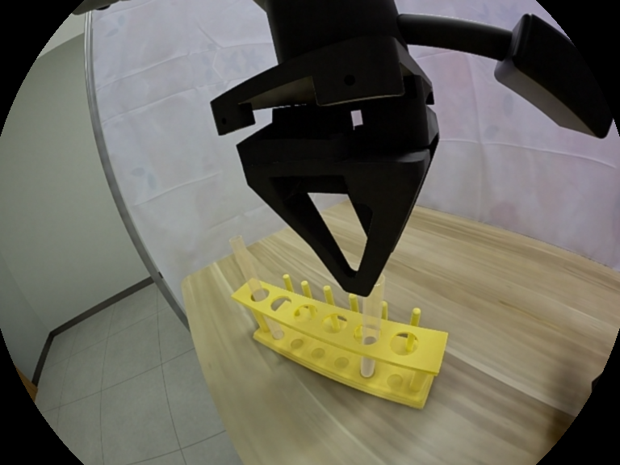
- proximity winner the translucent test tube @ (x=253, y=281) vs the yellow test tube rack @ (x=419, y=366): The yellow test tube rack
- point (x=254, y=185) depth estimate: 84 mm
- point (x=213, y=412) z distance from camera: 742 mm
